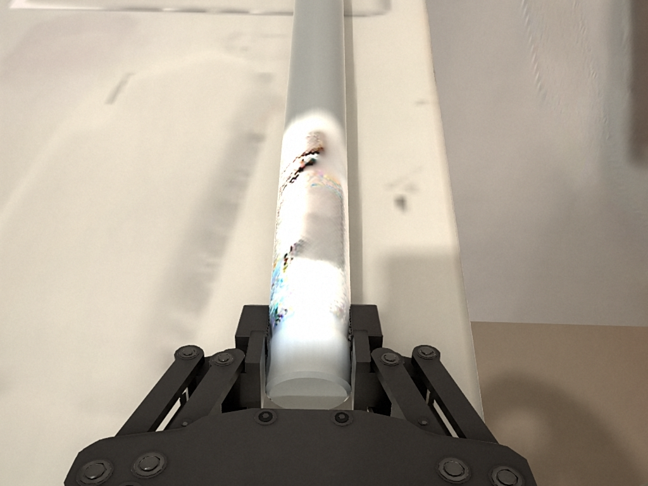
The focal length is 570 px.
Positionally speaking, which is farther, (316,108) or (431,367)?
(316,108)

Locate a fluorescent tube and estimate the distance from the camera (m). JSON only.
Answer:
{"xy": [318, 124], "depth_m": 0.210}

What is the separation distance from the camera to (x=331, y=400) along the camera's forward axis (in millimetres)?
160

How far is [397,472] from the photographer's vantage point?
112mm

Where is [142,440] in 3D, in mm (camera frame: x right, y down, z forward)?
(-37, 40, 118)

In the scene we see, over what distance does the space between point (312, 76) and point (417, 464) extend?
16.3 centimetres

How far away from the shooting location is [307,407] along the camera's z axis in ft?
0.537

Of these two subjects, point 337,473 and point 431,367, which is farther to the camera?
point 431,367

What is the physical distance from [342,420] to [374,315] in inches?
1.87

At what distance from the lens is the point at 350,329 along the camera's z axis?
16.3cm

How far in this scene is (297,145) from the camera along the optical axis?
20.5 centimetres

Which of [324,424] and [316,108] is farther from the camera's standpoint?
[316,108]

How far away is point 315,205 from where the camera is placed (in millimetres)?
184

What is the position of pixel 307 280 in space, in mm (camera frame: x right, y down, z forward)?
(-5, 11, 166)

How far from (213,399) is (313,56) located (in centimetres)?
15.8

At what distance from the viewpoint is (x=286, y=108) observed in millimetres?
230

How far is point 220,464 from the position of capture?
0.113 m
